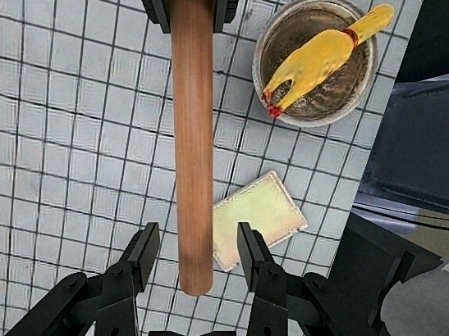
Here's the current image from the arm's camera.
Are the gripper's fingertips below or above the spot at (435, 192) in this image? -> The gripper's fingertips appear below the spot at (435, 192) in the image.
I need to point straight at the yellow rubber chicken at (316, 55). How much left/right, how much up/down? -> The horizontal and vertical correction to target the yellow rubber chicken at (316, 55) is 0.105 m right and 0.135 m up.
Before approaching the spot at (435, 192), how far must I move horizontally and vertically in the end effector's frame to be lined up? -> The alignment correction needed for the spot at (435, 192) in the gripper's own frame is 0.381 m right and 0.040 m down.
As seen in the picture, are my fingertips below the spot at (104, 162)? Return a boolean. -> True.
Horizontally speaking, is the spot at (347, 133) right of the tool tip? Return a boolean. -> true
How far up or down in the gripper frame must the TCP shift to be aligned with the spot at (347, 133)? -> In the end effector's frame, the spot at (347, 133)'s up/down displacement from the approach line is 0.057 m up.
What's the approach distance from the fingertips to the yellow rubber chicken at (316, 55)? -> Along the gripper's pointing direction, the yellow rubber chicken at (316, 55) lies ahead of the fingertips by 0.072 m.
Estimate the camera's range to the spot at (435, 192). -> Along the camera's viewing axis, the spot at (435, 192) is 0.288 m out.
